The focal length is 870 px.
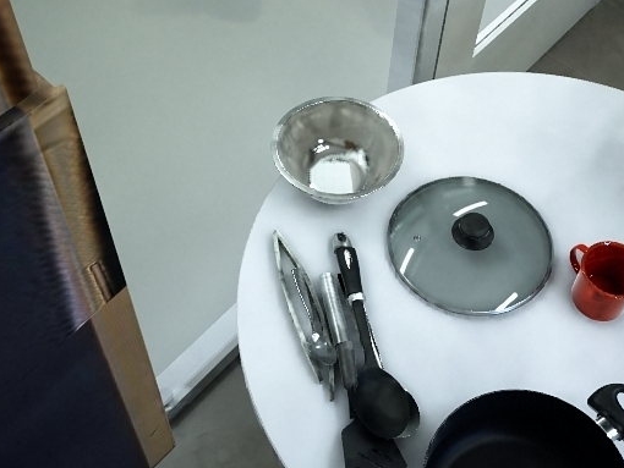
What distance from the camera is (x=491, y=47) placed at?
2.12 meters

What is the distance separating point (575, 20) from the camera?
258.0cm

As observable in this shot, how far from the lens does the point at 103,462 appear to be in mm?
796

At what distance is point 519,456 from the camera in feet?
3.66

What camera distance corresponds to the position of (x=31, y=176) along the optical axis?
0.49 m

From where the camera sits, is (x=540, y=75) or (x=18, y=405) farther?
(x=540, y=75)

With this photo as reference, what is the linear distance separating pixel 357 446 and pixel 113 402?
0.44m

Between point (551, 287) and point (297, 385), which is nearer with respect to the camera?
point (297, 385)

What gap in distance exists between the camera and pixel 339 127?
1.38 m

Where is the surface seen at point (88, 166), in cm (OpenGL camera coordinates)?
(-13.4, 4.1, -52.7)

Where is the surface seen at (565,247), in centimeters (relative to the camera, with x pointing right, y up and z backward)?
(38.3, -2.0, -130.0)

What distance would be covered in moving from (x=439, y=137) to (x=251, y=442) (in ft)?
2.74

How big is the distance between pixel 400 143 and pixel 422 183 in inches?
3.51

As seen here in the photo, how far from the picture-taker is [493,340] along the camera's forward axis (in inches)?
47.73

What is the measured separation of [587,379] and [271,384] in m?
0.43

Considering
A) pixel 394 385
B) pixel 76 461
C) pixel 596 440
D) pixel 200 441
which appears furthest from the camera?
pixel 200 441

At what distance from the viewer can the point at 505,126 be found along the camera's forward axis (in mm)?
1431
